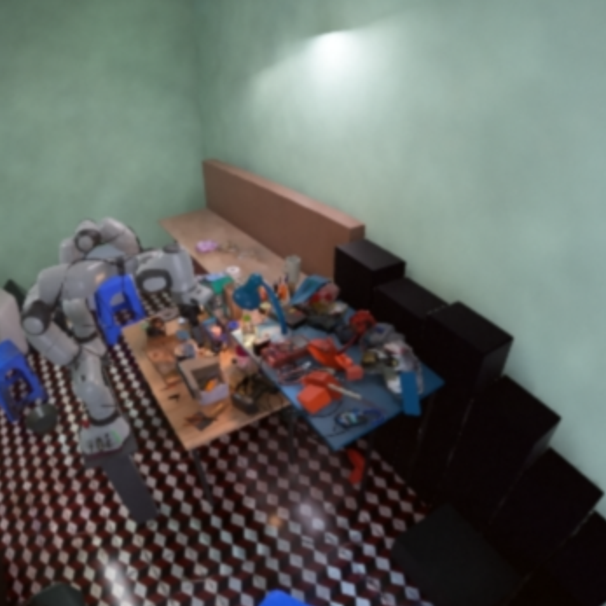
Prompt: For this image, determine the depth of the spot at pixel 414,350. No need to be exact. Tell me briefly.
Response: Somewhere near 1.7 metres.

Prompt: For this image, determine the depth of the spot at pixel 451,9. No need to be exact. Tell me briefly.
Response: Somewhere near 1.2 metres.

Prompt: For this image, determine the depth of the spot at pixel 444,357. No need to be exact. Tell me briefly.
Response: Somewhere near 1.5 metres.

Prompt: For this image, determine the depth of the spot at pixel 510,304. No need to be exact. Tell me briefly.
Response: Somewhere near 1.4 metres.

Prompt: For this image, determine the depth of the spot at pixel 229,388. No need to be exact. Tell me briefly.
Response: Somewhere near 1.8 metres.

